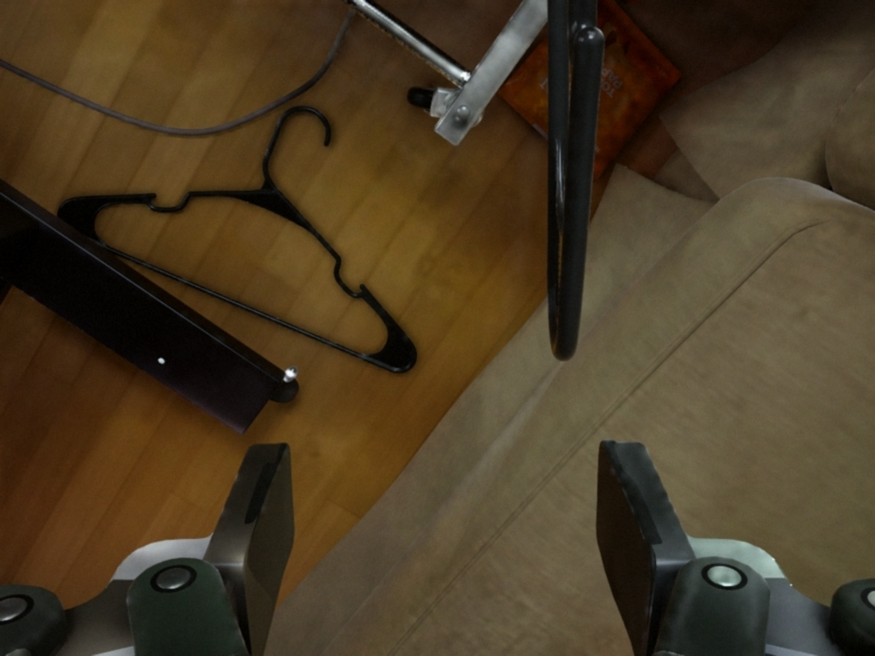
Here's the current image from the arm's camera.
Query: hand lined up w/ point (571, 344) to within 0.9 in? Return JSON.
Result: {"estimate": false}
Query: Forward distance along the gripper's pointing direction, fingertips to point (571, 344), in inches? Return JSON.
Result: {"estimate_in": 2.7}
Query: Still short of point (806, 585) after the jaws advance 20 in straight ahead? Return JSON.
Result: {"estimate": false}
